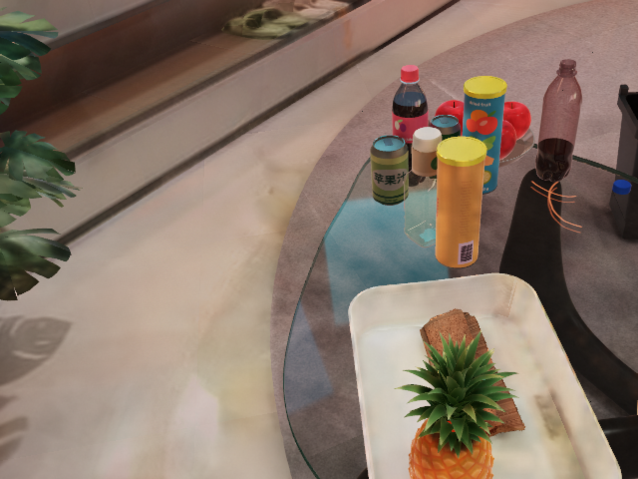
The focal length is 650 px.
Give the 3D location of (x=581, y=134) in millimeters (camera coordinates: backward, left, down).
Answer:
(-2083, -841, -337)

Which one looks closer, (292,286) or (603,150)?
(292,286)

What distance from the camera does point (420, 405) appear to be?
2.717 feet

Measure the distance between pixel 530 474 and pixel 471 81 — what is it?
65.1 centimetres

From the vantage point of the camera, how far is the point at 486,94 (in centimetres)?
106.6

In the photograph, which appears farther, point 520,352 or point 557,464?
point 520,352

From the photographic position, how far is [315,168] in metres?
2.076

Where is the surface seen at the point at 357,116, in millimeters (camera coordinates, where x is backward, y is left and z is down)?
(-2338, -138, -442)

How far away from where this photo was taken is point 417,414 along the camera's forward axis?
62.9cm

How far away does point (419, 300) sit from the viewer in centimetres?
92.0

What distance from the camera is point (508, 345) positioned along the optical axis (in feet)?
2.929

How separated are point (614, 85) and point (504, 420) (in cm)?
194.0

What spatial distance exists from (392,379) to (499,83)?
54.3 centimetres

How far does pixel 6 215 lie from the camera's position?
114.4 centimetres

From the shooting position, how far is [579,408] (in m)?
0.739

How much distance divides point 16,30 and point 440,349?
0.713 m
